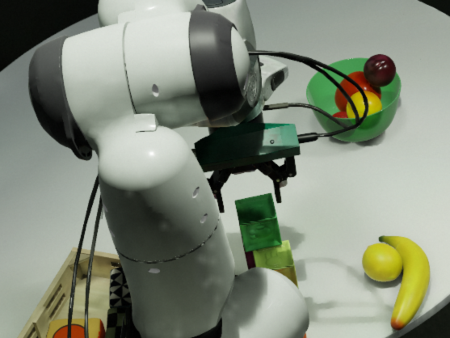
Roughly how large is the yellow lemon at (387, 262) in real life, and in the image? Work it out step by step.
Actual size ≈ 5.8 cm
Opposite edges: (361, 262), (402, 262)
Size in pixels = 402 - 361 = 41 px
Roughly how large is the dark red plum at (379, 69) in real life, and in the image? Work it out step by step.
Actual size ≈ 5.1 cm
Opposite edges: (379, 54), (379, 87)
Size in pixels = 87 - 54 = 33 px
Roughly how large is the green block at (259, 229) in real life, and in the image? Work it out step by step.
Actual size ≈ 7.5 cm
Opposite edges: (253, 196), (263, 248)
Size in pixels = sqrt((263 - 253)^2 + (248 - 196)^2) = 53 px
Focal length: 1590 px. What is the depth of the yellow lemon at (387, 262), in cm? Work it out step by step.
Depth = focal length * actual size / size in pixels = 1590 * 5.8 / 41 = 224.9 cm
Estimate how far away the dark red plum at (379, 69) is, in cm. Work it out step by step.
Depth = focal length * actual size / size in pixels = 1590 * 5.1 / 33 = 245.7 cm
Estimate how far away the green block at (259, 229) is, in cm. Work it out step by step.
Depth = focal length * actual size / size in pixels = 1590 * 7.5 / 53 = 225.0 cm
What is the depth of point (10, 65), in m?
2.831
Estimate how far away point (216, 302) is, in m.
1.601
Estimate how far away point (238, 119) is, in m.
1.939
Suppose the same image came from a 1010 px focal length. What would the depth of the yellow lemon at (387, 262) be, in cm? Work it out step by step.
Depth = focal length * actual size / size in pixels = 1010 * 5.8 / 41 = 142.9 cm
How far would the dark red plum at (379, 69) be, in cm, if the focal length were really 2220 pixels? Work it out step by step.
Depth = focal length * actual size / size in pixels = 2220 * 5.1 / 33 = 343.1 cm
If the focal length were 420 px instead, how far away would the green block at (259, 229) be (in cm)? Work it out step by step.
Depth = focal length * actual size / size in pixels = 420 * 7.5 / 53 = 59.4 cm
